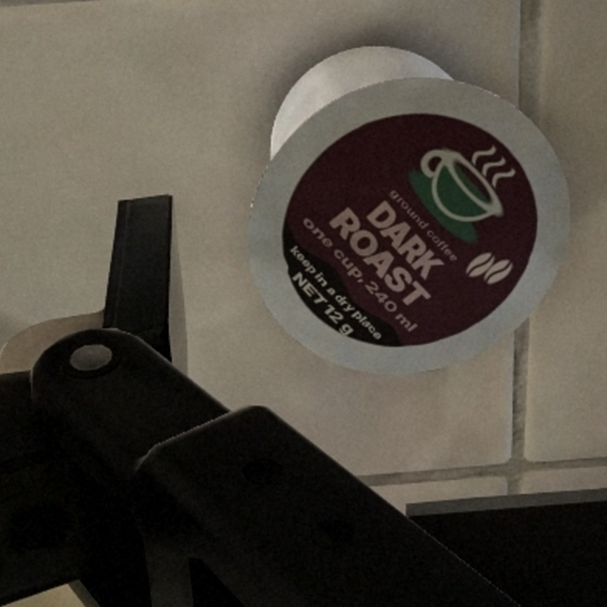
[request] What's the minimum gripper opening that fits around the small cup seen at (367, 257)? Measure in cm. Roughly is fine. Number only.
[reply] 5
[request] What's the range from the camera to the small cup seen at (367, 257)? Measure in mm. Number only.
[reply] 184
